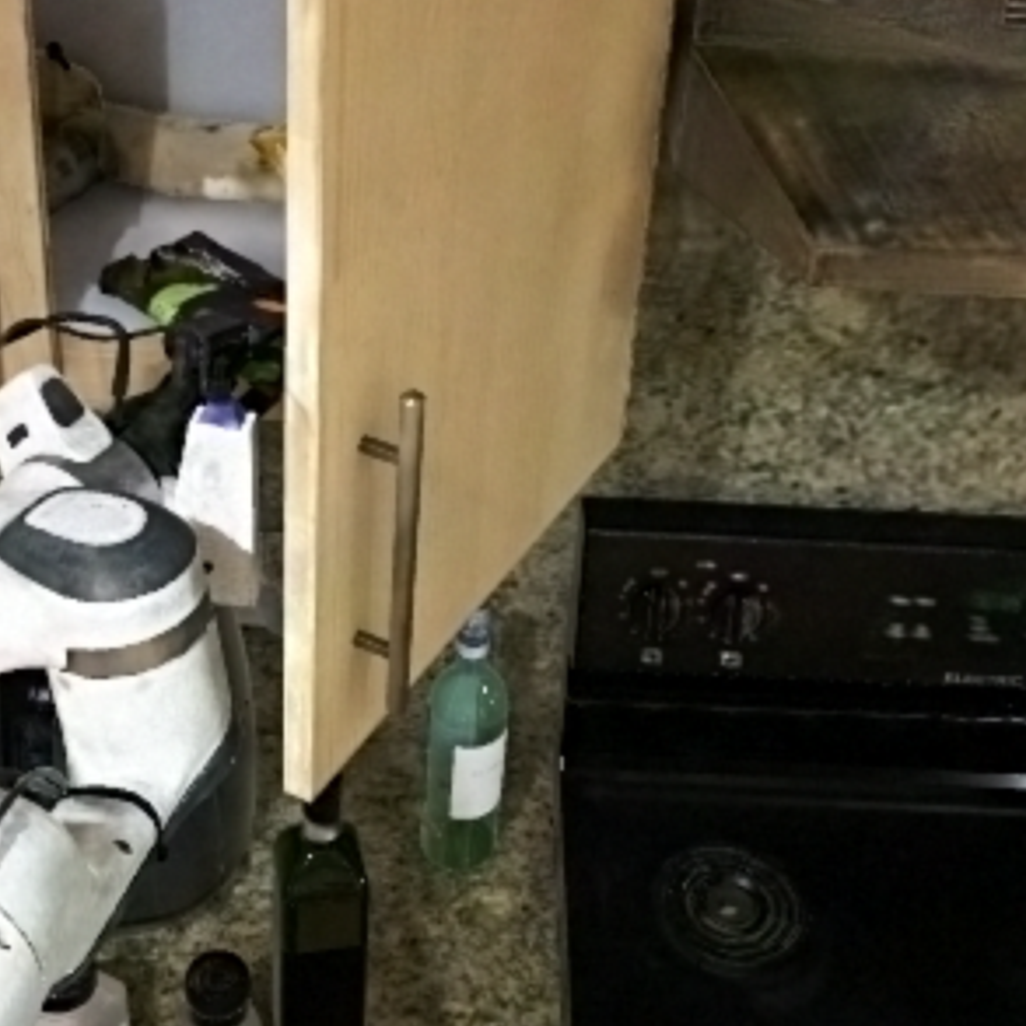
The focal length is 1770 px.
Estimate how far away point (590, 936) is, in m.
1.558
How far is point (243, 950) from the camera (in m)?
1.595
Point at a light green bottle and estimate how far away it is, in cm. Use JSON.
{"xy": [463, 695], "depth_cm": 157.7}
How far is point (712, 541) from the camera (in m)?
1.596
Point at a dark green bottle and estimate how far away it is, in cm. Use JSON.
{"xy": [309, 856], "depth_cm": 138.3}
